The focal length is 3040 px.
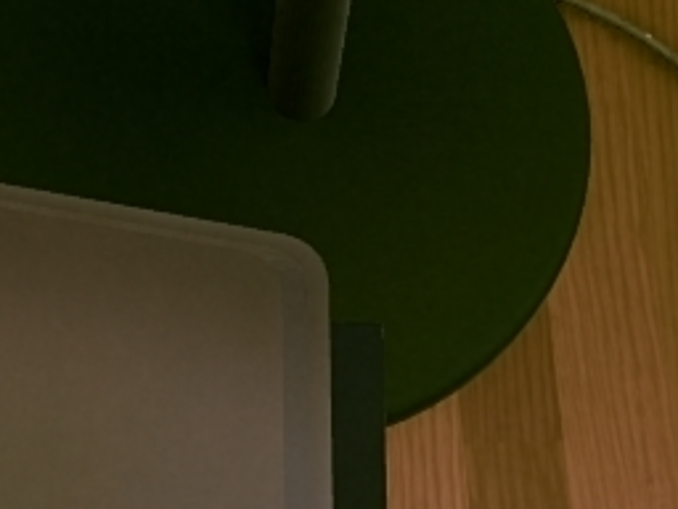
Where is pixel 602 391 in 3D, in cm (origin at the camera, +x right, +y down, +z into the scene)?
(12.2, 6.3, 141.4)

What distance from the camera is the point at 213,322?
3.325 feet

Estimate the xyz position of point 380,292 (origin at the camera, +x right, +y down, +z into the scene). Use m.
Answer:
(0.019, 0.018, 1.393)

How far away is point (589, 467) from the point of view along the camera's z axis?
4.595 feet

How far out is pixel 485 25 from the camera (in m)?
1.448

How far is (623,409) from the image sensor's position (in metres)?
1.412

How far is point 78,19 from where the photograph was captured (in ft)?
4.686

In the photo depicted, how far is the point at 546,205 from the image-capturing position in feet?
4.658

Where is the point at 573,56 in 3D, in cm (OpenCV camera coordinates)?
(11.1, -9.4, 145.0)

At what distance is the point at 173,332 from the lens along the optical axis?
101.1cm

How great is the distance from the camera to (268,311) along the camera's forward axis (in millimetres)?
1017

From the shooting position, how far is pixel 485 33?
4.746 ft
